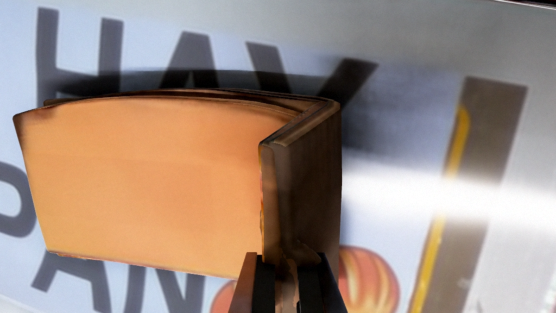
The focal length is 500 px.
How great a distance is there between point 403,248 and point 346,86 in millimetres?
89

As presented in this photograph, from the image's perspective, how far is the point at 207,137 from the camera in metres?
0.252

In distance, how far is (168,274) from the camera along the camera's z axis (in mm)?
318

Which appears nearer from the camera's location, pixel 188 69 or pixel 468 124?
pixel 468 124

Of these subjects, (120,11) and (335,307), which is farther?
(120,11)

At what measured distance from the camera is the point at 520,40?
222 mm

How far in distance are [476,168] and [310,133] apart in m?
0.092

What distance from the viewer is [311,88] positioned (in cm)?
25.7

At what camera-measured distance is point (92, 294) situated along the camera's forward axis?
34.1cm

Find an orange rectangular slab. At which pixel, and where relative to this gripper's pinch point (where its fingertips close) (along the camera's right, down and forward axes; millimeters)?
[238,162], offset (-23, -48, 43)

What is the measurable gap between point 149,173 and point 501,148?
0.177 meters

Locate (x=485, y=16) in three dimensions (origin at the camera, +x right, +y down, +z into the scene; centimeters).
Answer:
(9.2, -6.2, 22.4)

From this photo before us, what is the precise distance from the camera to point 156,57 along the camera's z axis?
0.283 metres

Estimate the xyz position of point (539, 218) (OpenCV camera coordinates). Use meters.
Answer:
(0.123, 0.029, 0.236)

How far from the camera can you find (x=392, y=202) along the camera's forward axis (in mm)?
258

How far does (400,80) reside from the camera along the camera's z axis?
242 millimetres

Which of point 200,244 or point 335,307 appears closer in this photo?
point 335,307

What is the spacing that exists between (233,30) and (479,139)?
13.4cm
